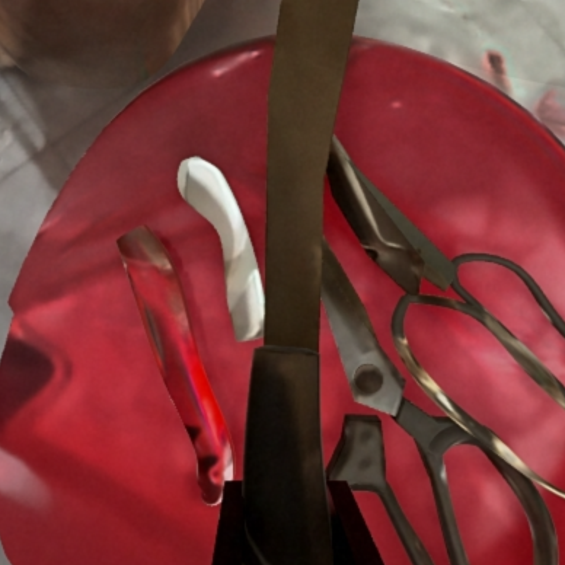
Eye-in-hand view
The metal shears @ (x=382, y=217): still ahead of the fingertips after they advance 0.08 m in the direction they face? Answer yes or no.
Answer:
No.
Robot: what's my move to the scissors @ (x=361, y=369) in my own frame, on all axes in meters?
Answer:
Right 0.042 m / up 0.027 m / forward 0.055 m.
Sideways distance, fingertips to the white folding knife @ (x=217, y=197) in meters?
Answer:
Left 0.029 m.
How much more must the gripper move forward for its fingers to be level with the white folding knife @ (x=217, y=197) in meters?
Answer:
Around 0.056 m.
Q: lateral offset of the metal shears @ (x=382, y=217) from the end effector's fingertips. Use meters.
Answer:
Right 0.053 m.
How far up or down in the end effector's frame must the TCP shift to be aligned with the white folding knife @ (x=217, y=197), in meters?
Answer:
Up 0.112 m.
